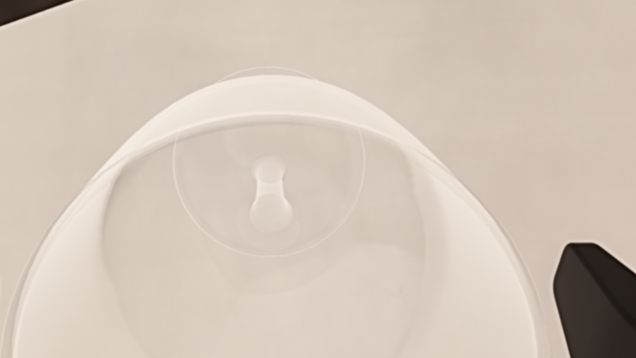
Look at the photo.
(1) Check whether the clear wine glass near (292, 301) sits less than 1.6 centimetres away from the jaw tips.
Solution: No
